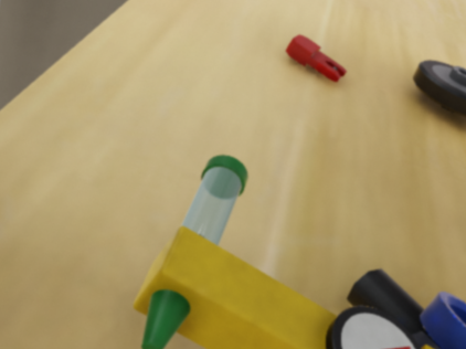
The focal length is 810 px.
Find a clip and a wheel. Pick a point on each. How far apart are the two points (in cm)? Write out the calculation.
Clip: at (310, 52), depth ~ 38.3 cm
Wheel: at (448, 93), depth ~ 39.9 cm
Gap across the image ~ 7.0 cm
Depth gap = 39.9 - 38.3 = 1.6 cm
Total distance = sqrt(gap across the image**2 + depth gap**2) = sqrt(7.0**2 + 1.6**2) = 7.2 cm
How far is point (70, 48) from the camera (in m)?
1.519
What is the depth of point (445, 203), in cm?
31.9
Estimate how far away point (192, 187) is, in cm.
25.1
